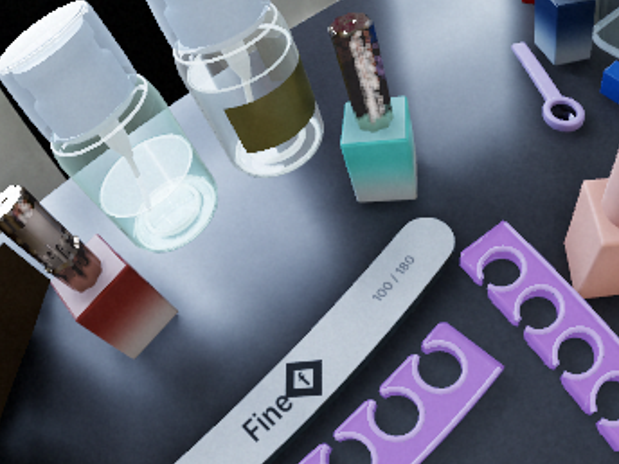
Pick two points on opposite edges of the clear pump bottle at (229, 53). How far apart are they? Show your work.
True size ≈ 5.0 cm
Edges: (181, 78), (287, 25)
Size in pixels = √((287 − 181)² + (78 − 25)²) = 119 px
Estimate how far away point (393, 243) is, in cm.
16.9
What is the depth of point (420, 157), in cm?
20.0
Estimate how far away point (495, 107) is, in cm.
20.1
